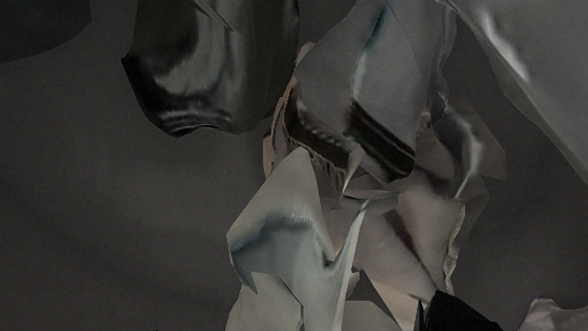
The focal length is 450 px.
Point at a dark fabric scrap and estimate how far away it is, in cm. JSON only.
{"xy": [247, 43], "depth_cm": 13.0}
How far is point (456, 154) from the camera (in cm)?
15.6
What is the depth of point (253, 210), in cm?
9.2
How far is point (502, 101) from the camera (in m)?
0.195
